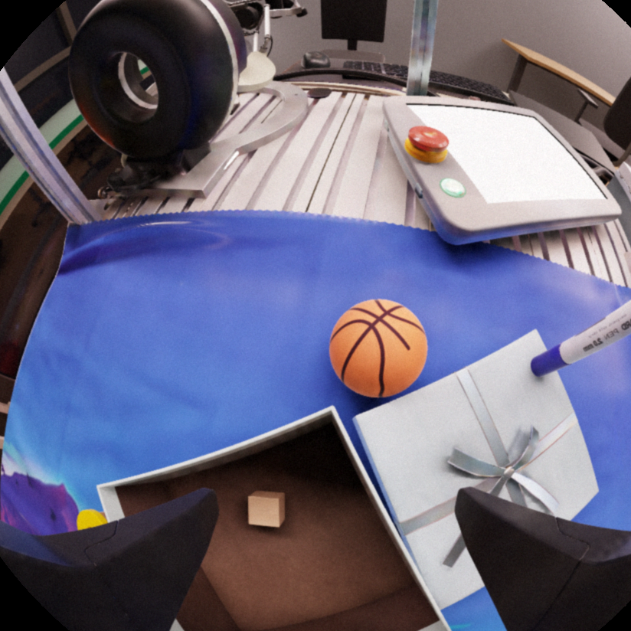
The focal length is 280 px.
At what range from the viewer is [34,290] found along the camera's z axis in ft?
3.422

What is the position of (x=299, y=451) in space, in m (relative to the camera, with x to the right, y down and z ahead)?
(-0.011, 0.091, 0.176)

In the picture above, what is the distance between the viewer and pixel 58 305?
244 mm

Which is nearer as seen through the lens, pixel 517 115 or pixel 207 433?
pixel 207 433

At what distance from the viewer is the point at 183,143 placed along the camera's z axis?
25.3 cm

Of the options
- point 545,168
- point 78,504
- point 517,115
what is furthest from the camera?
point 517,115

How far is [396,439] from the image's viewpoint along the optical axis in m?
0.148

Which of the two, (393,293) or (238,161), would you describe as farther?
(238,161)

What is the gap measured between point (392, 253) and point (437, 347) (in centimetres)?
8.9

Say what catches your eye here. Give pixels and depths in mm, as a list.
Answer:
- small orange basketball [392,361]: 142 mm
- wooden cube [273,507]: 144 mm
- teach pendant tablet [465,147]: 239 mm

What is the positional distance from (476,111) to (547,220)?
20.6cm

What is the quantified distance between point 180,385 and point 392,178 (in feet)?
0.950

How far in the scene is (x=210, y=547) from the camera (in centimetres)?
14.7

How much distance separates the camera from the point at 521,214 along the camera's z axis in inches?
7.81

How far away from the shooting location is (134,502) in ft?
0.414

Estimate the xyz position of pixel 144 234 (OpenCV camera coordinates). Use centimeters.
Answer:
(-18.3, -8.5, 25.7)

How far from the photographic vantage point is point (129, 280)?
0.246 m

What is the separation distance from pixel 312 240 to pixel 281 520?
219 mm
